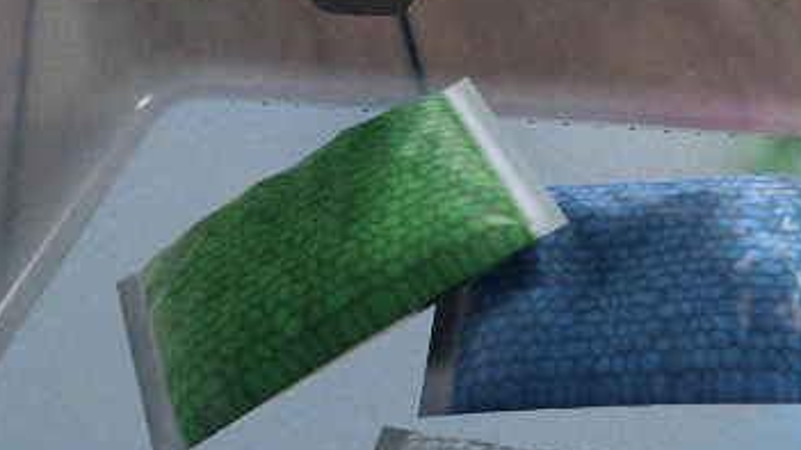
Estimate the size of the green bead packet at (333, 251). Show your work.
Real span: about 7.0 cm
Opposite edges: (134, 371), (513, 143)
Span in the image = sqrt((513 - 134)^2 + (371 - 143)^2) = 442 px
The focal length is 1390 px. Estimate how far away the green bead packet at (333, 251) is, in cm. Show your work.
Distance from the camera = focal length * real span / span in the image = 1390 * 7.0 / 442 = 22.0 cm
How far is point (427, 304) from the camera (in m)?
0.209
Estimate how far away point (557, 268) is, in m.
0.215
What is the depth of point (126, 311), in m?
0.232
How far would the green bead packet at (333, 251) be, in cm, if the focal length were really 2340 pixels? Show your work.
Distance from the camera = focal length * real span / span in the image = 2340 * 7.0 / 442 = 37.1 cm
